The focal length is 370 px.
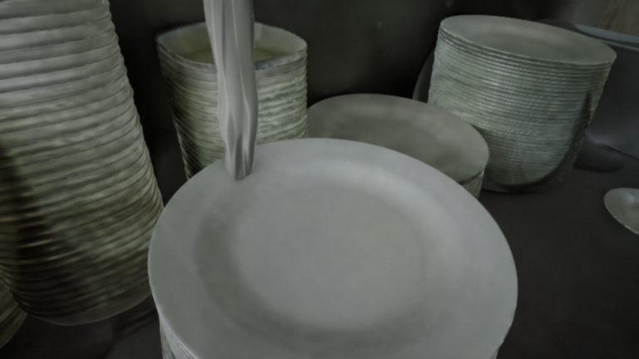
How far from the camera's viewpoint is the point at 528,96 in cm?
49.6

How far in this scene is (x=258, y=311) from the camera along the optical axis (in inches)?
8.70

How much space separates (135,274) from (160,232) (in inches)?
3.76

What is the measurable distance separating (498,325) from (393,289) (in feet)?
0.211

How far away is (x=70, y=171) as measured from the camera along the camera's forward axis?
249 millimetres

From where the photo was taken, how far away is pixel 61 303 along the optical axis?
0.290 m

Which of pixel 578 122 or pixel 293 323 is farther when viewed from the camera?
pixel 578 122

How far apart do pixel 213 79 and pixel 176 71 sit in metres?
0.042

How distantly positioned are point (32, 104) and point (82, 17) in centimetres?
6.1

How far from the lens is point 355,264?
259 millimetres

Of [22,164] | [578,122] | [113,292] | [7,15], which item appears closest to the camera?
[7,15]

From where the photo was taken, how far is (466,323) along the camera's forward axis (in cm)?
21.0

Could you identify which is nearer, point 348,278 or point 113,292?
point 348,278

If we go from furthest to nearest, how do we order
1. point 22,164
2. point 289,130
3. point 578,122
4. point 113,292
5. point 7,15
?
point 578,122 → point 289,130 → point 113,292 → point 22,164 → point 7,15

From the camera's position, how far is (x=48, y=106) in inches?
8.93

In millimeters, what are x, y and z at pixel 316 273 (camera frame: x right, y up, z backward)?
(-2, -65, -250)

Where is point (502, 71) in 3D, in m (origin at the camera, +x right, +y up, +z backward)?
(0.249, 0.147, -0.497)

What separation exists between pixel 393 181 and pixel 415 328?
14.5 cm

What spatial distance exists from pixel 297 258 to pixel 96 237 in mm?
158

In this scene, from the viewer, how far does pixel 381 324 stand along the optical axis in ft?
0.725

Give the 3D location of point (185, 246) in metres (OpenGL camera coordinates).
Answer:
(-0.089, -0.045, -0.244)

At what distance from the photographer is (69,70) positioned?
22.7 cm

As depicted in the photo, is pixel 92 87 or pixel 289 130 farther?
pixel 289 130
